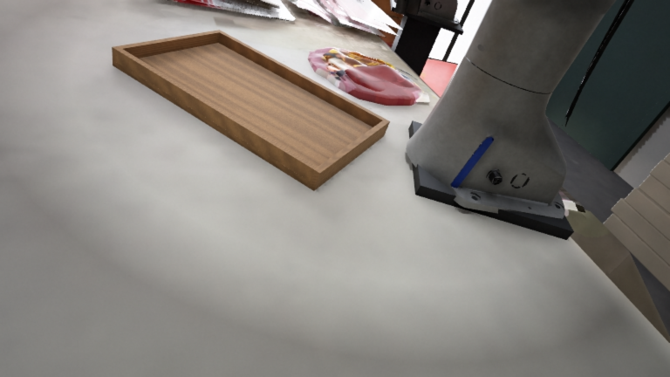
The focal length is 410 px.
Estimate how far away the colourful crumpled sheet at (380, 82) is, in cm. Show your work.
Real size ≈ 22.8 cm
Endpoints: (308, 58), (429, 99)
Size in the image = √((429 − 308)² + (99 − 58)²) = 128 px
Distance from the camera = focal length × real size / size in the image = 410 × 22.8 / 128 = 73.0 cm
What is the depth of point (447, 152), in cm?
49.2
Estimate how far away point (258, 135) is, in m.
0.448
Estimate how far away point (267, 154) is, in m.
0.453
